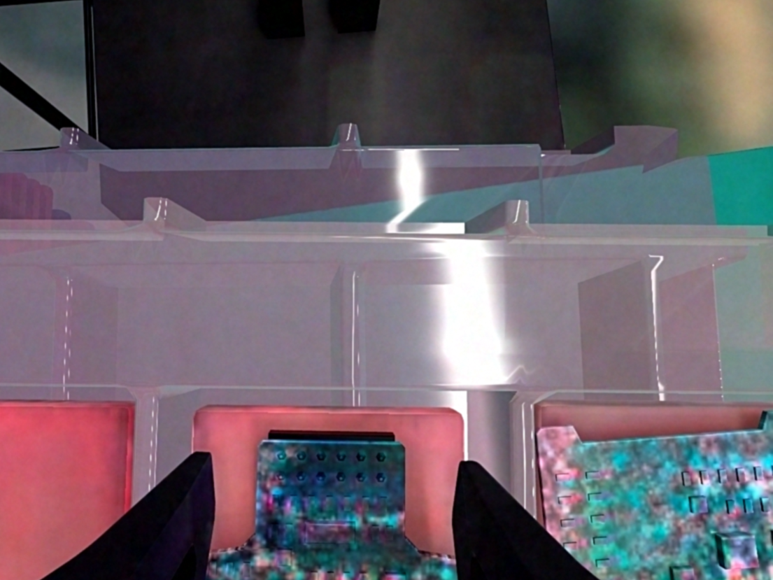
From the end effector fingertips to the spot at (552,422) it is 0.05 metres.
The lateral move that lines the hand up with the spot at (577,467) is 0.05 metres to the right.
